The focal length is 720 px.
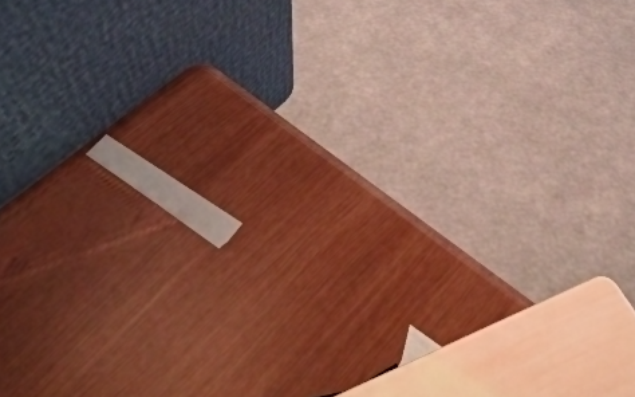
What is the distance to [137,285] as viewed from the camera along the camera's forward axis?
350 mm

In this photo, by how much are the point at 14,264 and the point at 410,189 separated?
33.40 inches

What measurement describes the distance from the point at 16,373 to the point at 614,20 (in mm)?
1304

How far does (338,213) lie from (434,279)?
0.059 metres

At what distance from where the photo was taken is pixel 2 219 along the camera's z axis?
36.6 centimetres

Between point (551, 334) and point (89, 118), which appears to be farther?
point (89, 118)

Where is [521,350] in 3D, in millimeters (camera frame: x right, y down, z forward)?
(65, 48, 230)

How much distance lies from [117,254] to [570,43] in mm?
1156

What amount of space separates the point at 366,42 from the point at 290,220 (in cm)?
98.9

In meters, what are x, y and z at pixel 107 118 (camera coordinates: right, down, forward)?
(-0.114, -0.044, 0.396)

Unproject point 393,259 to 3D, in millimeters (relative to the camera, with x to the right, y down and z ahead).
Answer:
(38, 30, 357)

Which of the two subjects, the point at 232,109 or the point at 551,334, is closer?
the point at 551,334

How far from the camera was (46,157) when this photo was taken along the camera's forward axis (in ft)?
1.237

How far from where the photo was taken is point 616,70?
1.281 metres

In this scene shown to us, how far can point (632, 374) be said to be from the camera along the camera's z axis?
227 millimetres

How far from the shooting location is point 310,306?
345 millimetres

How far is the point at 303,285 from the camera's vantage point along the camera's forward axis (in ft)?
1.149

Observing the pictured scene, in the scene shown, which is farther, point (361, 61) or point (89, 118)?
point (361, 61)

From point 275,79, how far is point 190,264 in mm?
201

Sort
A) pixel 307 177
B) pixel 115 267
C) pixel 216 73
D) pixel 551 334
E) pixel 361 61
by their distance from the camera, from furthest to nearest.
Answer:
pixel 361 61 → pixel 216 73 → pixel 307 177 → pixel 115 267 → pixel 551 334

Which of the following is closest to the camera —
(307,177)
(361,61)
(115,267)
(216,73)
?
(115,267)

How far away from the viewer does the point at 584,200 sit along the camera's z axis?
1143 mm

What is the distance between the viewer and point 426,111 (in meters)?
1.227
